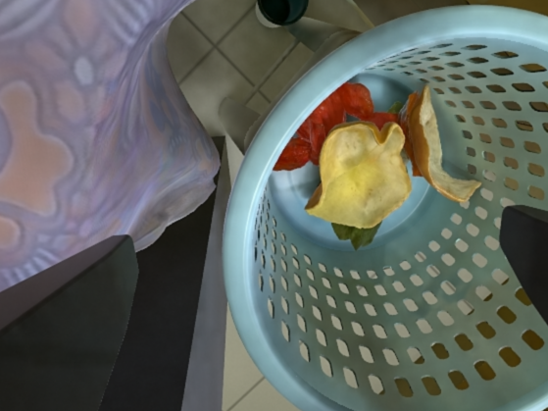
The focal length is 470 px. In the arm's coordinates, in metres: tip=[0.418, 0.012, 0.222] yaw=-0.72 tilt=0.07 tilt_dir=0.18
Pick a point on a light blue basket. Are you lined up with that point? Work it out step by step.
Light blue basket: at (392, 38)
Going straight down, the gripper lands at: (276, 126)
Gap right in the image ~ 0.063 m
Gap up in the image ~ 0.041 m
Image right, in the arm's axes = (cos(yaw), sin(yaw)) = (cos(-0.72), sin(-0.72)) = (0.752, -0.659)
Image up, in the arm's axes = (-sin(yaw), cos(yaw)) = (0.659, 0.752)
Move = gap right * image right + gap up * image up = 0.063 * (0.752, -0.659) + 0.041 * (0.659, 0.752) = (0.074, -0.011) m
Target = tip + move = (0.418, 0.012) + (0.074, -0.011) = (0.492, 0.001) m
Length of the move = sqrt(0.074**2 + (-0.011)**2) = 0.075 m
Lined up (within 0.02 m)? 0.075 >= 0.02, so no
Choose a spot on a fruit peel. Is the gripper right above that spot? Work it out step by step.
Fruit peel: at (368, 161)
Going straight down, the gripper lands at: (276, 126)
Gap right in the image ~ 0.097 m
Gap up in the image ~ -0.077 m
Image right, in the arm's axes = (cos(yaw), sin(yaw)) = (cos(-0.72), sin(-0.72)) = (0.752, -0.659)
Image up, in the arm's axes = (-sin(yaw), cos(yaw)) = (0.659, 0.752)
Move = gap right * image right + gap up * image up = 0.097 * (0.752, -0.659) + (-0.077) * (0.659, 0.752) = (0.022, -0.122) m
Target = tip + move = (0.418, 0.012) + (0.022, -0.122) = (0.440, -0.110) m
Length of the move = sqrt(0.022**2 + (-0.122)**2) = 0.124 m
Lined up (within 0.02 m)? 0.124 >= 0.02, so no
